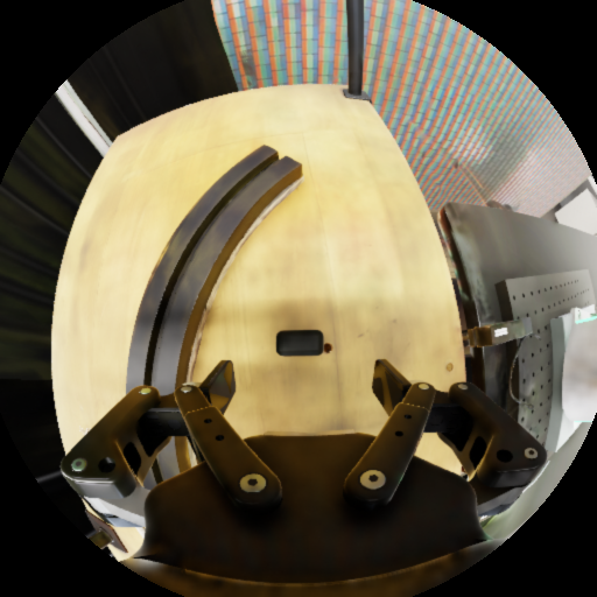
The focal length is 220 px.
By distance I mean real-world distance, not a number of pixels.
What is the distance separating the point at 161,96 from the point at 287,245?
0.54 meters

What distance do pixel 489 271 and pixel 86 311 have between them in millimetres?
533

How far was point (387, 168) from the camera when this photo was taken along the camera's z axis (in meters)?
0.24

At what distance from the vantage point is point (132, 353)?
0.541ft

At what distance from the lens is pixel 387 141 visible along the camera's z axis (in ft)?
0.84

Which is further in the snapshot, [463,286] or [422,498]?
[463,286]

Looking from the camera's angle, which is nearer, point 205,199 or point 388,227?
point 205,199

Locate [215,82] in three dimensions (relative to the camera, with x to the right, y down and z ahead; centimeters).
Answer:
(-19.0, -49.3, 30.1)

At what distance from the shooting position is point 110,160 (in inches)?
11.29

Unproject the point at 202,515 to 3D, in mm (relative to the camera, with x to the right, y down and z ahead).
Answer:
(-21, 47, 27)

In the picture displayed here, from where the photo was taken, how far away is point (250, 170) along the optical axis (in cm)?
20.6

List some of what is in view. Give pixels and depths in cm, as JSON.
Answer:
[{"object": "black curved track", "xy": [184, 317], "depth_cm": 16.9}, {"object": "black rounded block", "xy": [290, 344], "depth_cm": 12.4}]

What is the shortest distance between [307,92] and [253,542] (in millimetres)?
533

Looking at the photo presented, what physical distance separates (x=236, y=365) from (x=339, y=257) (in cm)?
14.4

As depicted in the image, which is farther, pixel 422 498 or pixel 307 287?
pixel 307 287

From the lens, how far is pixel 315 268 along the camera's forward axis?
0.21 metres

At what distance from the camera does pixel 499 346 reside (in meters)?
0.17

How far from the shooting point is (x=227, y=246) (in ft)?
0.62
